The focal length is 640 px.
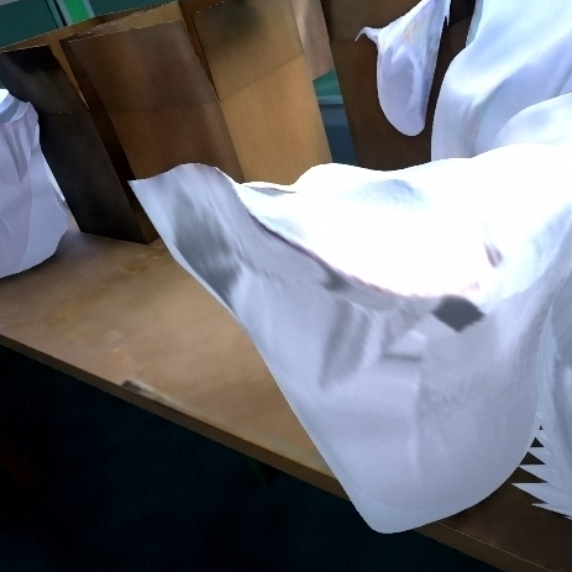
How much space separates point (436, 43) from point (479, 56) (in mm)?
191

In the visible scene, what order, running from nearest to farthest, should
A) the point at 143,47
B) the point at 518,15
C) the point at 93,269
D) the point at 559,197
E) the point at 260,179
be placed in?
the point at 559,197, the point at 518,15, the point at 143,47, the point at 260,179, the point at 93,269

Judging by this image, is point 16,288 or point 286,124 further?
point 16,288

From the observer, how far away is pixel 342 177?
0.384 meters

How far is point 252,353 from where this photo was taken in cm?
60.7

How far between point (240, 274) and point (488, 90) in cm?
27.7

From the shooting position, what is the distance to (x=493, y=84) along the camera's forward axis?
0.491 meters

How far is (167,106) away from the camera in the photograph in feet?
2.367

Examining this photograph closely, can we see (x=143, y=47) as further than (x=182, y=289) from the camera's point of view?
No

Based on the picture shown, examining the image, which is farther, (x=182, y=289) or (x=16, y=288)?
(x=16, y=288)

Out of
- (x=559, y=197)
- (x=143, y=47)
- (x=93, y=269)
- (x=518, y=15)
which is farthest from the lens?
(x=93, y=269)

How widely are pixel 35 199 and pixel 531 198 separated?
78.0 cm

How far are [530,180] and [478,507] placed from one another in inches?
8.47

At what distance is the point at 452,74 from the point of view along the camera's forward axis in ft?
1.832

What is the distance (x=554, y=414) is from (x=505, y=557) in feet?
0.393

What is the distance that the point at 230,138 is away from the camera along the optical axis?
0.697m

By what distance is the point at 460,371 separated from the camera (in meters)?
0.322

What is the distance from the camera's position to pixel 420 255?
0.295 m

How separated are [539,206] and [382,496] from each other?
0.183m

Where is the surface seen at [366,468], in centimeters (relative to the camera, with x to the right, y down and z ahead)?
(4.4, 10.0, 34.9)

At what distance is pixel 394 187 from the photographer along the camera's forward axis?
0.325 metres

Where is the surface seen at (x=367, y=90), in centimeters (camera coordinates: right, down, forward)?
(10.6, -25.4, 82.4)

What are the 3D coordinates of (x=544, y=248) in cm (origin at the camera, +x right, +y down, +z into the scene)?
(11.5, -1.7, 27.8)
